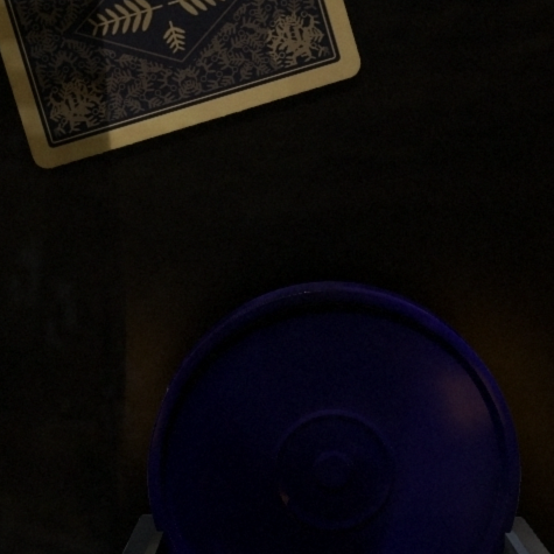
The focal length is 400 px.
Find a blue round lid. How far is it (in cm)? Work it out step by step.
Location: (415, 448)
Endpoints: (151, 436), (516, 436)
Apparent span = 516 - 151 = 365 px
True span: about 8.6 cm
Distance from the camera = focal length * true span / apparent span = 400 * 8.6 / 365 = 9.4 cm
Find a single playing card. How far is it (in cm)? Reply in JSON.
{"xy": [141, 29], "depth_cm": 10.3}
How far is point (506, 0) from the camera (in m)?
0.10
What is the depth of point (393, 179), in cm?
10.5
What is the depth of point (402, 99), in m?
0.10
